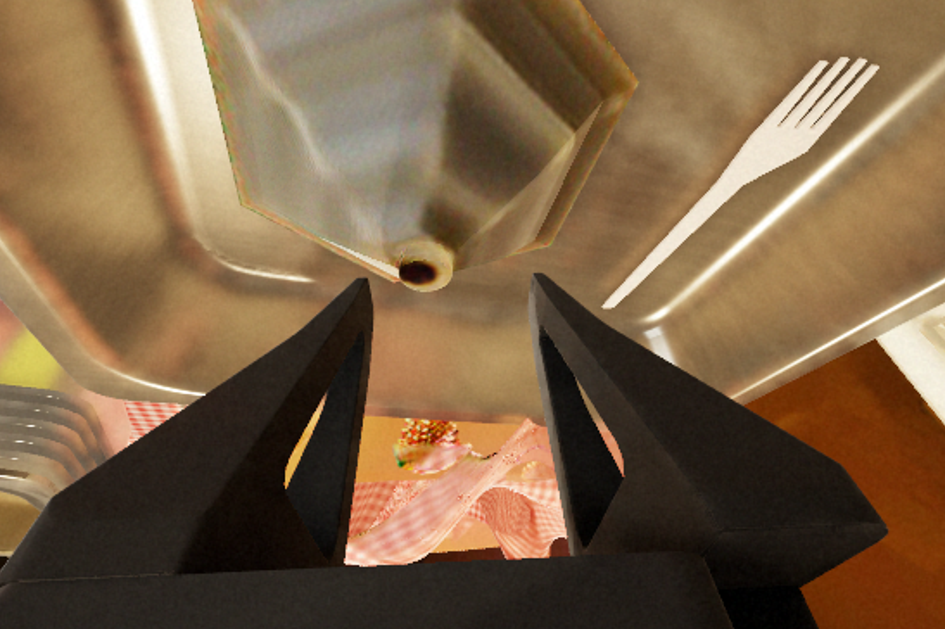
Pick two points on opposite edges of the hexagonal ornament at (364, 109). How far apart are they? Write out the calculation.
Real span ≈ 13.5 cm
Edge pixels: (233, 170), (585, 9)
Apparent span = √((585 - 233)² + (170 - 9)²) = 387 px
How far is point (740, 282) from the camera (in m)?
0.22
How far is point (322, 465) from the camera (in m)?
0.09
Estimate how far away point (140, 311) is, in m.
0.18
